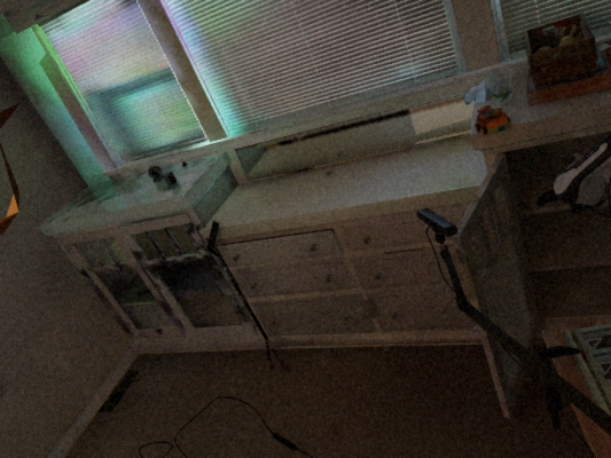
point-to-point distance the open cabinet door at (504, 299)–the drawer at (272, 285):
1.15 m
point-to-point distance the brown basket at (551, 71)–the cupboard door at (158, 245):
1.98 m
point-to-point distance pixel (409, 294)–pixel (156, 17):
1.77 m
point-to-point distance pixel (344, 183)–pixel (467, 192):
0.59 m
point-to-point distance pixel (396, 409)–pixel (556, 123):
1.35 m
